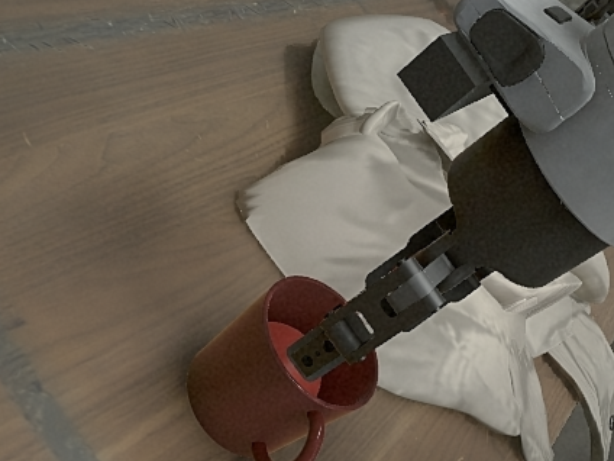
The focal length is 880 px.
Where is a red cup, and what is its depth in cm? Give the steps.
Position in the image: (244, 410)
Edge pixels: (231, 322), (331, 422)
Span in the image = sqrt((331 - 231)^2 + (422 - 322)^2) = 141 px
True span: about 7.9 cm
Depth = focal length * true span / span in the image = 880 * 7.9 / 141 = 49.3 cm
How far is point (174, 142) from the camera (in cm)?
61.2
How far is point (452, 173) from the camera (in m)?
0.400
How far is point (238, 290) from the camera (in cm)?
58.6
